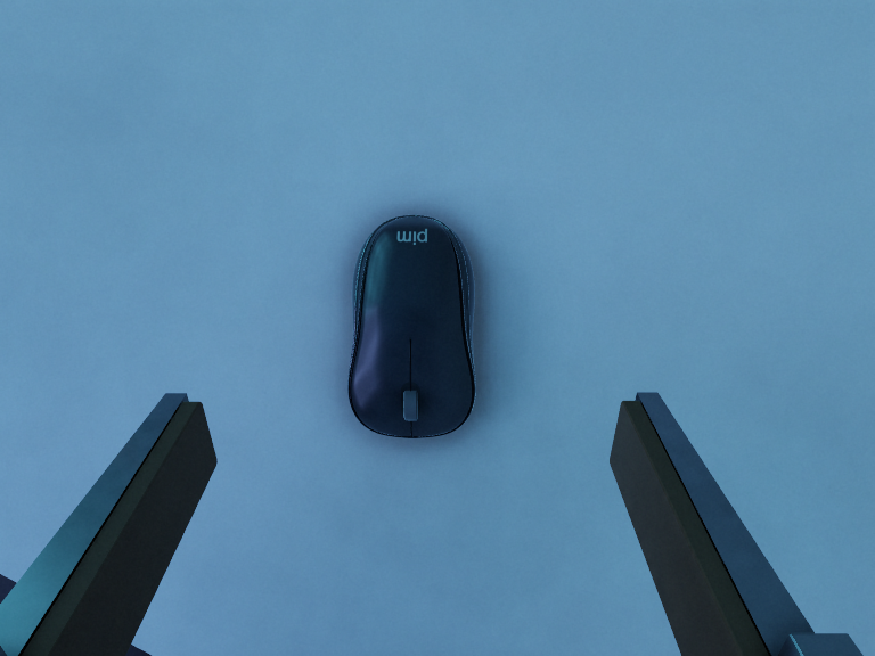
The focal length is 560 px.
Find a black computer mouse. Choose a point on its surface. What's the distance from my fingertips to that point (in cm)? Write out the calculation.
Where the fingertips would meet: pixel (412, 431), depth ≈ 10.3 cm
Black computer mouse: pixel (403, 309), depth ≈ 23.3 cm
Ahead = object depth - fingertip depth = 23.3 - 10.3 = 13.0 cm
Right of the fingertips ≈ -0.9 cm
Down from the fingertips ≈ -2.7 cm
Straight-line distance = √(ahead² + right² + down²) = √(13.0² + (-0.9)² + (-2.7)²) = 13.3 cm
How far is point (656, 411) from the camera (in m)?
0.095
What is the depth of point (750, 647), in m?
0.061
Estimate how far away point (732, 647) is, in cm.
6.2
